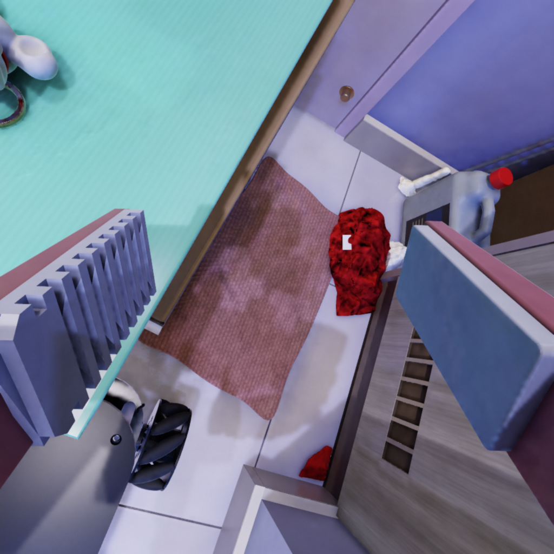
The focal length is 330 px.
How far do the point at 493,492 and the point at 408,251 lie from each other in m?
0.537

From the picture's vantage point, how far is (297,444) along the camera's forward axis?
2.612 ft

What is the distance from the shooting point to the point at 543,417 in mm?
39

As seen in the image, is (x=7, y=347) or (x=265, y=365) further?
(x=265, y=365)

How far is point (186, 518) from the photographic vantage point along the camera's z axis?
2.291ft

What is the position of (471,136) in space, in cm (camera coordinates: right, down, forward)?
(48.4, -35.0, 82.6)

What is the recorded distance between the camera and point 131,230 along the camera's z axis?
0.065m

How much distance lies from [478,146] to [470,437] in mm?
707

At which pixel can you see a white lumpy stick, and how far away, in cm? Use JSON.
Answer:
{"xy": [406, 188], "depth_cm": 99.2}

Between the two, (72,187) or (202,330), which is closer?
(72,187)

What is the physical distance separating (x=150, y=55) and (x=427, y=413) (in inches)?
25.23

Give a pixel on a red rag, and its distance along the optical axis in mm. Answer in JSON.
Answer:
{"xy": [321, 463], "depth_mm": 778}

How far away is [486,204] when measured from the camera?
0.765 metres

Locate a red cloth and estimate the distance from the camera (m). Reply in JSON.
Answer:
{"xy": [353, 279], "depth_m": 0.855}

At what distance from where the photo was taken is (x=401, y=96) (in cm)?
78.8

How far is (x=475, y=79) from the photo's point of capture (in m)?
0.692

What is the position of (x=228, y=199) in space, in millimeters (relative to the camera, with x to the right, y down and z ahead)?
(-35, -54, 234)

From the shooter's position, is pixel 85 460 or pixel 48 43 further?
pixel 85 460

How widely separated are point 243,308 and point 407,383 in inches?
15.39

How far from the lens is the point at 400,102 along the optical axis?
2.643 feet

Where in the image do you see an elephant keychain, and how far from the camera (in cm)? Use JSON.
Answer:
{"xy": [42, 67], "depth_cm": 14.6}
